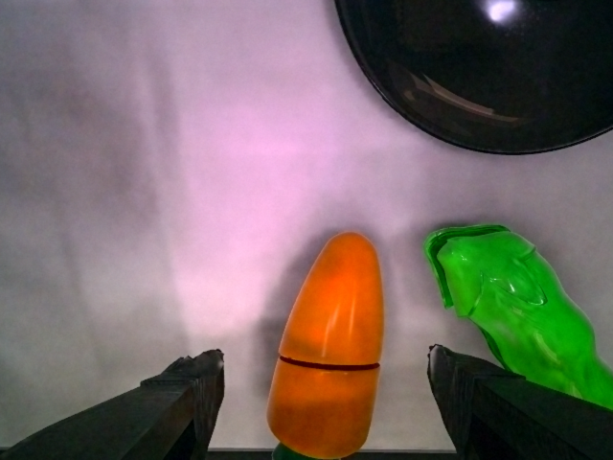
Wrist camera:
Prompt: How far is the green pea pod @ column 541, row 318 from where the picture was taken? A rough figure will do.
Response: 14 cm

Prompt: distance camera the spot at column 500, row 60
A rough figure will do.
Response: 14 cm

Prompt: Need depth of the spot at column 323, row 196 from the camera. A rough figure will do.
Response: 16 cm

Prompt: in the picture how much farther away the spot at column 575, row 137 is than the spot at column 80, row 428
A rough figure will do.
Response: 6 cm

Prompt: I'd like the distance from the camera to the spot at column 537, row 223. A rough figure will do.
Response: 17 cm

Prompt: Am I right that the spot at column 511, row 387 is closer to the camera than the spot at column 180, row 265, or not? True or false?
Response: true

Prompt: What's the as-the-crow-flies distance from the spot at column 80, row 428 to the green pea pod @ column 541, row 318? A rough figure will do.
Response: 12 cm

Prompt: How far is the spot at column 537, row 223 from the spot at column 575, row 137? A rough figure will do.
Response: 3 cm

